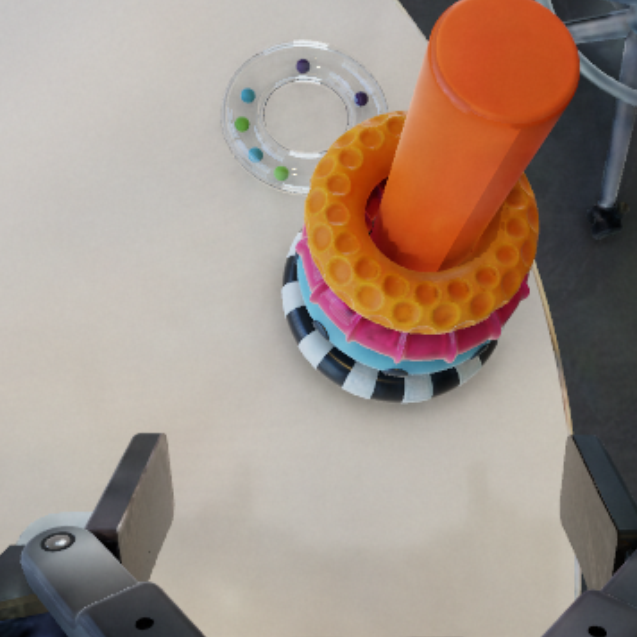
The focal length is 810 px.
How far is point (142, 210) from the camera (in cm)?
38.9
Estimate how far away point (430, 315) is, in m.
0.285
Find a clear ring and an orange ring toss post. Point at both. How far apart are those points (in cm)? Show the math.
Clear ring: pixel (349, 88), depth ≈ 39.9 cm
Orange ring toss post: pixel (528, 59), depth ≈ 20.5 cm
Offset in the image plane ≈ 7.5 cm
Depth offset = 39.9 - 20.5 = 19.4 cm
Straight-line distance = √(offset in the image plane² + depth offset²) = √(7.5² + 19.4²) = 20.8 cm
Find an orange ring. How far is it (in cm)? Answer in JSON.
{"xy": [367, 292], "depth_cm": 28.5}
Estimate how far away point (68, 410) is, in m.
0.360
